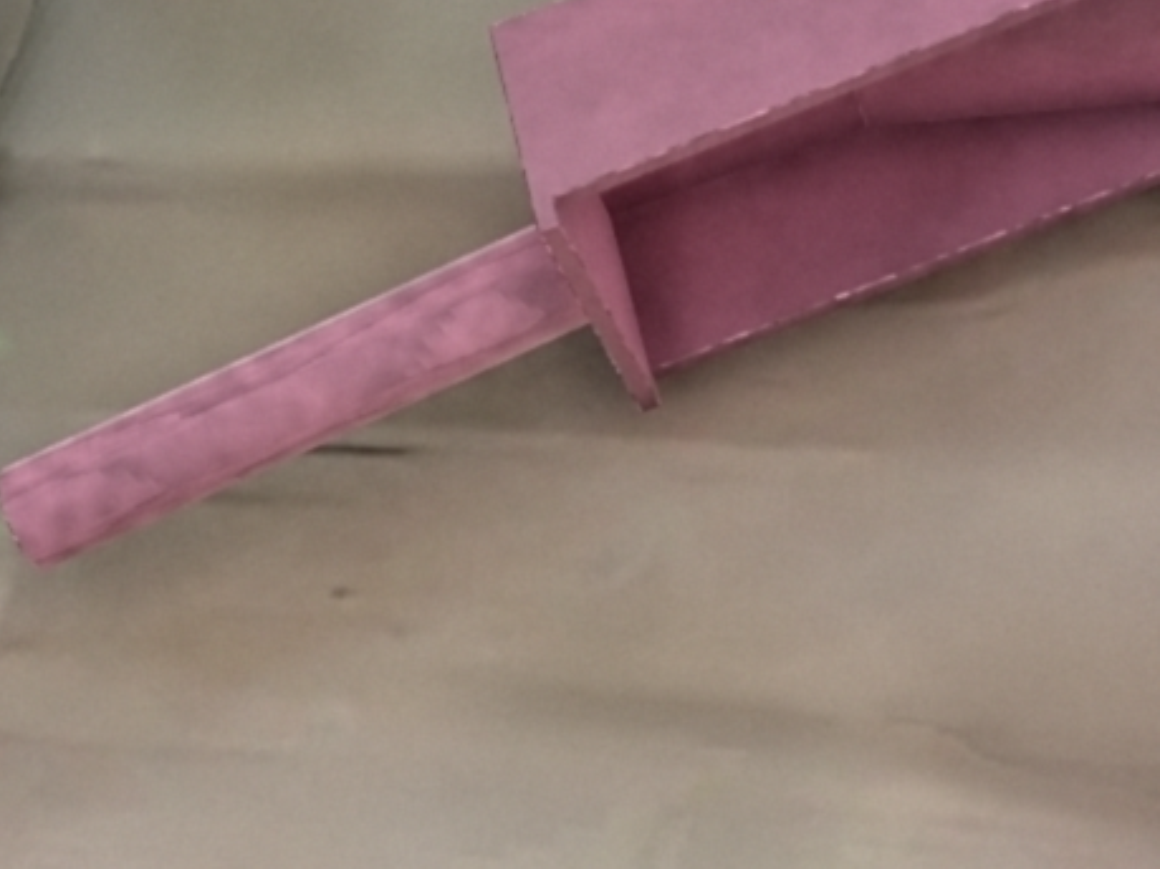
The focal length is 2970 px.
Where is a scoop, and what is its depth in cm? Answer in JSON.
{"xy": [665, 160], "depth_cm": 36.8}
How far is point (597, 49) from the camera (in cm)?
37.9
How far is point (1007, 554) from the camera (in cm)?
37.6
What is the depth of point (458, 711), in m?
0.392
